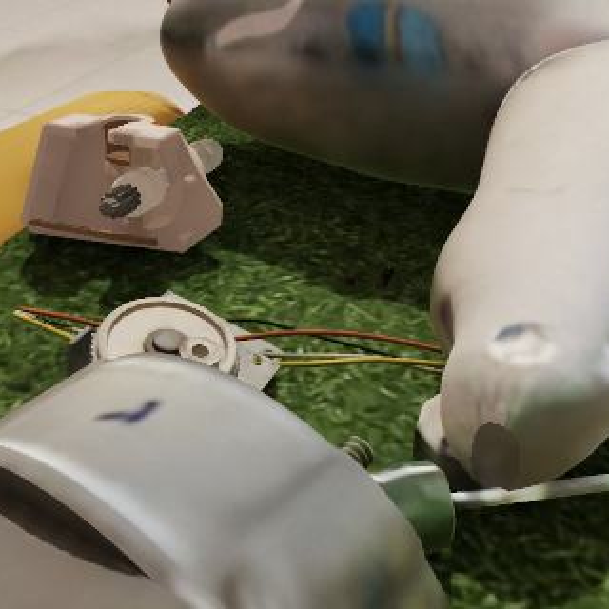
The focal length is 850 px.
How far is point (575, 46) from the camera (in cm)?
25.0
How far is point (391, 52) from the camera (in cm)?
27.2
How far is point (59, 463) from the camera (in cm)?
10.1
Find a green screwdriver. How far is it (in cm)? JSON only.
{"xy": [425, 493], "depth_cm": 17.9}
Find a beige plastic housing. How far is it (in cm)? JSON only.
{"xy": [120, 177], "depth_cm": 28.8}
